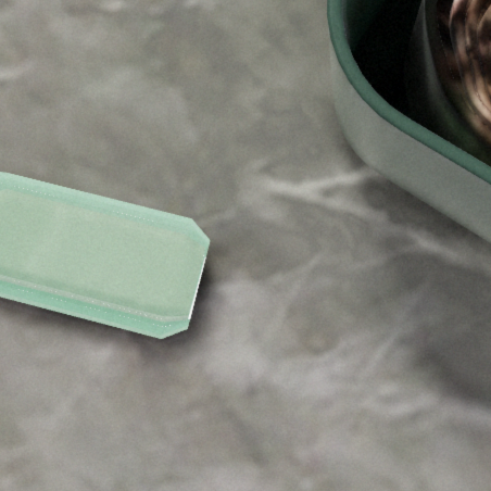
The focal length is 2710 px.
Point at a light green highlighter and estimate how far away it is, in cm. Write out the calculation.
Location: (25, 238)
Edges: (72, 316), (102, 196)
Size in the image = sqrt((102 - 72)^2 + (316 - 196)^2) = 124 px
Physical size: about 2.7 cm
Depth = focal length * physical size / size in the image = 2710 * 2.7 / 124 = 59.0 cm
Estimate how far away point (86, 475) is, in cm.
59.1
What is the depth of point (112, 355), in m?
0.595
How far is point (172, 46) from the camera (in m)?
0.606
